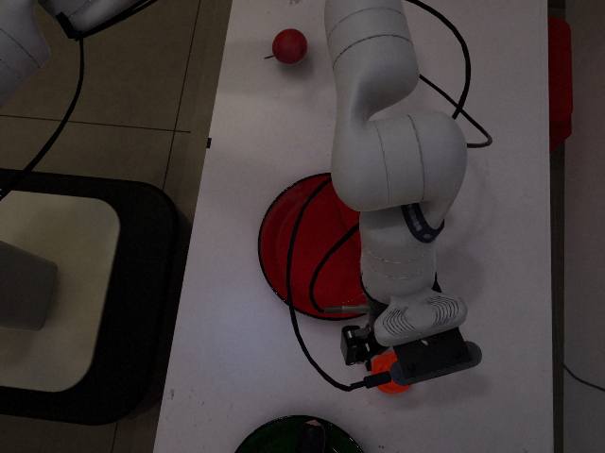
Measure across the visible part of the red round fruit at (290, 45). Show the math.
Actual size ≈ 6.2 cm
Endpoints: (281, 63), (298, 31)
Size in the image = √((298 − 281)² + (63 − 31)²) = 36 px
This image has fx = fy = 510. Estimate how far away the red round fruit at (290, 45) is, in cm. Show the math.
Distance from the camera = focal length × actual size ÷ size in the image = 510 × 6.2 ÷ 36 = 87.8 cm
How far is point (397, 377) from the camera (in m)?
0.490
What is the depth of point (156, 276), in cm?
116.9
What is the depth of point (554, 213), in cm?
141.5
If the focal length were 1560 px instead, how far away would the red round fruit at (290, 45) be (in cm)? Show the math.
Distance from the camera = focal length × actual size ÷ size in the image = 1560 × 6.2 ÷ 36 = 268.7 cm
